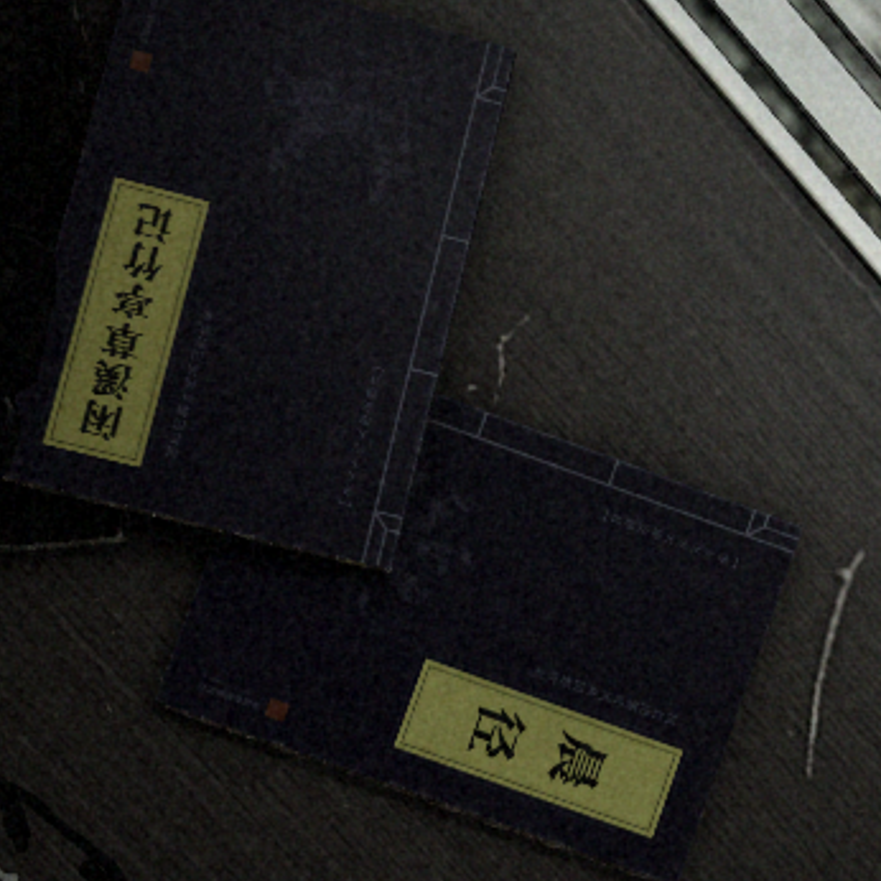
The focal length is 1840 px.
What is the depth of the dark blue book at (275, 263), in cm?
59.2
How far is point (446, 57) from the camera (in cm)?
62.0
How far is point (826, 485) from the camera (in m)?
0.63
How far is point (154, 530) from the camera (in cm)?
61.7
